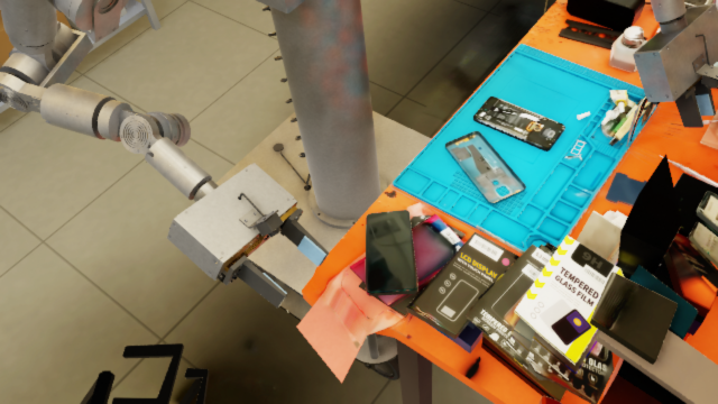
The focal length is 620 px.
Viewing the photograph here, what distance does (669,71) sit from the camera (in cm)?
91.0

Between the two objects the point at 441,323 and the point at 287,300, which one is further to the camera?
the point at 287,300

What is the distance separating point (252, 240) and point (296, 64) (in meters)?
0.432

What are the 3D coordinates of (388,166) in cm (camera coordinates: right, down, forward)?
(7.4, -8.8, 155.3)

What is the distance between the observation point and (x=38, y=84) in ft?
3.028

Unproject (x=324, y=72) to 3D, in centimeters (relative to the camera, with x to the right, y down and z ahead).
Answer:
(-6.0, -22.9, 110.3)

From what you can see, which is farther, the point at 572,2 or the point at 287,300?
the point at 287,300

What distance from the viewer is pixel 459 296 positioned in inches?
35.89

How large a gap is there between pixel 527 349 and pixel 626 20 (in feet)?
2.686

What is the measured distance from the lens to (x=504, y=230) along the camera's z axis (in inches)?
41.11

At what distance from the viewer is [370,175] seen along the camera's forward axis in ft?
4.499

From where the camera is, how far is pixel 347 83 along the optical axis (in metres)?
1.139

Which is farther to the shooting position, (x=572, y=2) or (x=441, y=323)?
(x=572, y=2)

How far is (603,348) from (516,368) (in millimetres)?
126

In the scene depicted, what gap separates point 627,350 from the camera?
2.486ft

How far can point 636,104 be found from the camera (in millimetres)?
1185

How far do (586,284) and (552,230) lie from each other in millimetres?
190

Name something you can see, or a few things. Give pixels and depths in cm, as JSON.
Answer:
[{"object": "phone back cover", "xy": [472, 165], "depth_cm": 113.6}, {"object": "blue silicone repair mat", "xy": [537, 209], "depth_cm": 106.4}]
